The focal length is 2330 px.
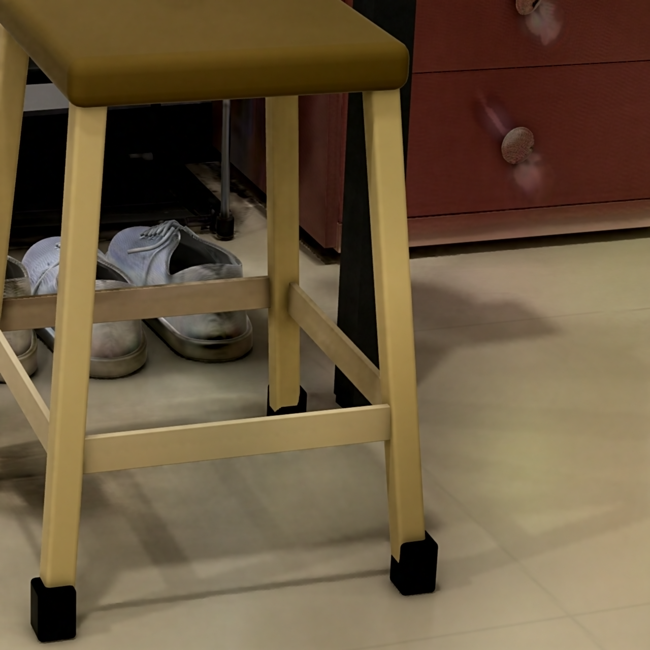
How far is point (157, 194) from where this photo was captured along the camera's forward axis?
2.741m

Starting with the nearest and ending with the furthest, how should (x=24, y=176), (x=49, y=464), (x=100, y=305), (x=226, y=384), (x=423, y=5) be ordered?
(x=49, y=464) < (x=100, y=305) < (x=226, y=384) < (x=423, y=5) < (x=24, y=176)

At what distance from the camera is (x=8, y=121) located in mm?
1913

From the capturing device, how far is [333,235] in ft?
8.441

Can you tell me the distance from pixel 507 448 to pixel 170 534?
0.364 metres

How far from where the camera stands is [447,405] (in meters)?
2.238

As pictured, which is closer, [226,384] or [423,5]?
[226,384]

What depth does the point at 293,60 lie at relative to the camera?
1.711 m

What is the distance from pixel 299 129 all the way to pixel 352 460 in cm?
60.0

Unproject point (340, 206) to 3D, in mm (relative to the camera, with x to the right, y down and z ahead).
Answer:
(18, -130, 2557)

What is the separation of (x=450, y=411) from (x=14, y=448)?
1.380 feet

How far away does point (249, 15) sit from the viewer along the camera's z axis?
1.796m

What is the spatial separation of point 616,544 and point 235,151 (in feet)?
3.269

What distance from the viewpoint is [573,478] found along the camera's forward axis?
209.9 cm

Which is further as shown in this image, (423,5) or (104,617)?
(423,5)

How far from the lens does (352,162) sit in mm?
2130

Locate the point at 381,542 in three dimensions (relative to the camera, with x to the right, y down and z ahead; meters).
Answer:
(0.047, 0.183, 1.961)
